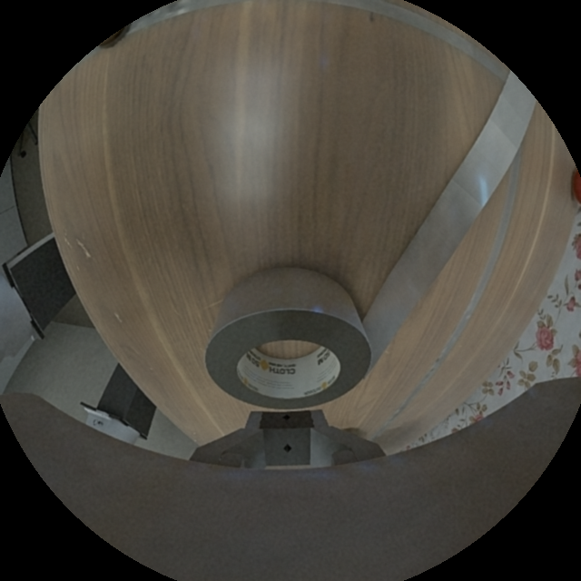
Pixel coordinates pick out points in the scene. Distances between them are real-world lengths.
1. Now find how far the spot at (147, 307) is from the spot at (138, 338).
about 5.9 cm
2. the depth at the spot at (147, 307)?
about 17.5 cm
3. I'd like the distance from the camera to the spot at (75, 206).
about 11.1 cm
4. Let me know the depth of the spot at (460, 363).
about 26.3 cm
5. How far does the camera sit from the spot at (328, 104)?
about 9.4 cm
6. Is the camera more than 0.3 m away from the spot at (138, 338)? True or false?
false
